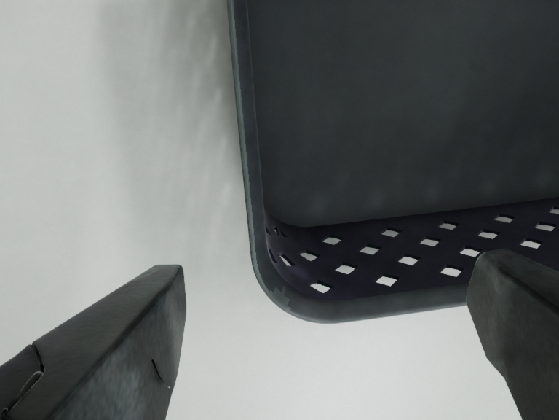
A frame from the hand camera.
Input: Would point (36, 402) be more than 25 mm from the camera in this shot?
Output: Yep.
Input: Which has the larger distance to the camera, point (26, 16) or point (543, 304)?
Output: Point (26, 16).
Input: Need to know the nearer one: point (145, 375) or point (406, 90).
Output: Point (145, 375).
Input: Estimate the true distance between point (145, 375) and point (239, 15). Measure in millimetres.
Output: 107 mm.
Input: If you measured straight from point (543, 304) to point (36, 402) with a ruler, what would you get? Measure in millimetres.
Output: 64 mm.
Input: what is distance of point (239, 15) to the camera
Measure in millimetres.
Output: 162 mm.
